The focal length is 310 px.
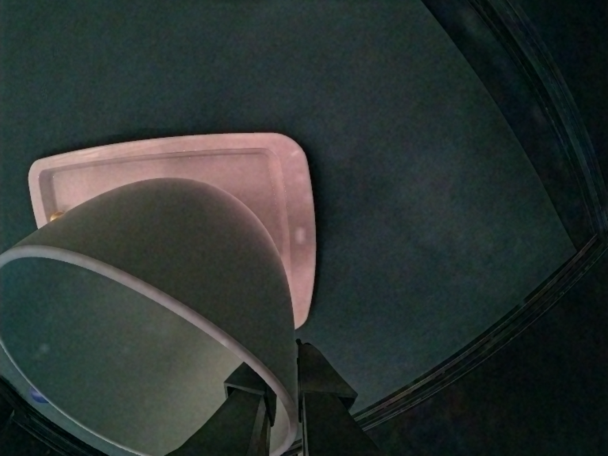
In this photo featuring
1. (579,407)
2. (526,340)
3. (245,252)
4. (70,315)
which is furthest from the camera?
(526,340)

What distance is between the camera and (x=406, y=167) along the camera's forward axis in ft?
0.609

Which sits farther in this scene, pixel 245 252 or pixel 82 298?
pixel 82 298

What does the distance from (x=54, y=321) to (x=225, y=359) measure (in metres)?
0.096

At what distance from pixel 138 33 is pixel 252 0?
0.073 metres

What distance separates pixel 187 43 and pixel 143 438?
8.52 inches

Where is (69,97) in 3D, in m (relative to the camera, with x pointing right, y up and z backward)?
(-0.163, 0.091, -0.160)

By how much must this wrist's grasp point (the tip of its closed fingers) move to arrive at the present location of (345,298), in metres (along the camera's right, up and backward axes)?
(0.037, -0.007, -0.119)

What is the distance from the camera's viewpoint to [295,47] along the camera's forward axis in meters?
0.155

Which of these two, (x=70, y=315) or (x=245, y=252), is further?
(x=70, y=315)

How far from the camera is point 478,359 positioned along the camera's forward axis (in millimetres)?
242

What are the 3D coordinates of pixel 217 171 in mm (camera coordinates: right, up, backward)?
(-53, 35, -185)

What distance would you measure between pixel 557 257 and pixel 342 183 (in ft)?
0.697

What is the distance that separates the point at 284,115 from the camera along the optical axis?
0.173 metres

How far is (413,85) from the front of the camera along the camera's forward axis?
0.163 m

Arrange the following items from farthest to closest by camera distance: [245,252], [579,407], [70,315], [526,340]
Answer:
[526,340] > [579,407] > [70,315] > [245,252]

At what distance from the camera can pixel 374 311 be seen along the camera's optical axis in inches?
9.28

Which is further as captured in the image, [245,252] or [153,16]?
[153,16]

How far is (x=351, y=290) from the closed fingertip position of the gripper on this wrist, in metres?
0.122

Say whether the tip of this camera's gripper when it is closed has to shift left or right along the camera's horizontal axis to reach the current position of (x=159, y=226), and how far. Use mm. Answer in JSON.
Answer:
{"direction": "left", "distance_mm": 33}

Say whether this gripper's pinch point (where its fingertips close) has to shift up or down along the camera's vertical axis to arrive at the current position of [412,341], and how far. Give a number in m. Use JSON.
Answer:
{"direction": "down", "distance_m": 0.054}

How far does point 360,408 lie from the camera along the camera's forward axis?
300 millimetres

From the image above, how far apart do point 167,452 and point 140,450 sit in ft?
0.046

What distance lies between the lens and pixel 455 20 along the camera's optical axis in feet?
0.473

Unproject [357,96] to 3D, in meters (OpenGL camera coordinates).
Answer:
(0.031, 0.076, -0.167)

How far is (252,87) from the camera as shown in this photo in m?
0.165

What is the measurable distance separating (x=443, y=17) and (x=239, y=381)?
8.19 inches
